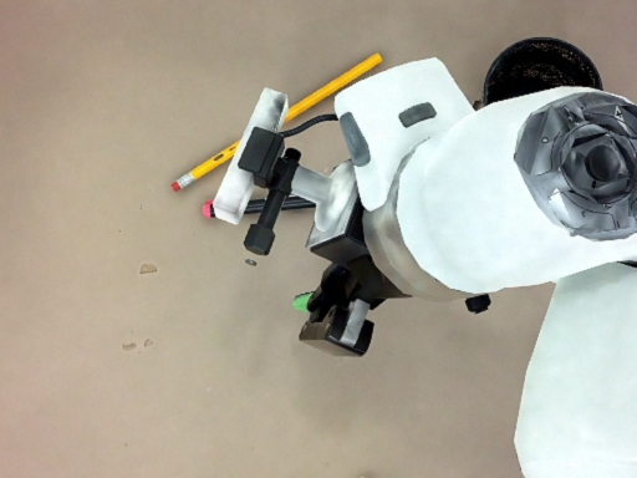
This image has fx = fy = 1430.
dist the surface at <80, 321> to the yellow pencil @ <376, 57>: 297mm.
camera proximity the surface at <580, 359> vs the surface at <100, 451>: The surface at <580, 359>.
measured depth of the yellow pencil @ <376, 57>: 1082mm.
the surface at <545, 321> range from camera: 711mm.
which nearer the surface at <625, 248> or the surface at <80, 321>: The surface at <625, 248>.
